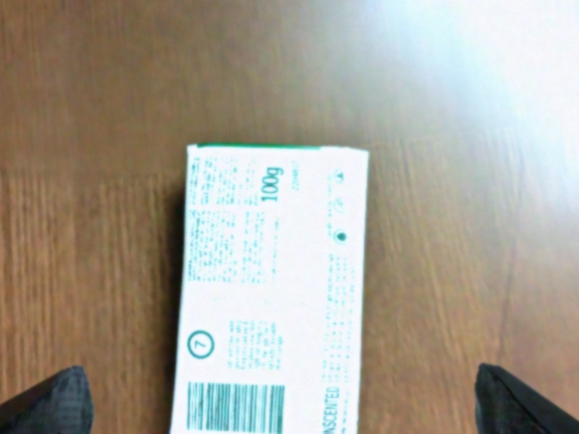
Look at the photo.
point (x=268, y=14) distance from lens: 16.6cm
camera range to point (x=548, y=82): 16.2cm
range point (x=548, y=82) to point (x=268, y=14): 10.6cm
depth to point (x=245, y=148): 13.2cm
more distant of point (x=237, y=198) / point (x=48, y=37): point (x=48, y=37)
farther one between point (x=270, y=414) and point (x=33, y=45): point (x=33, y=45)
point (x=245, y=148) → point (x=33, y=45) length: 9.7cm
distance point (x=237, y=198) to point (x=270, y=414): 6.1cm
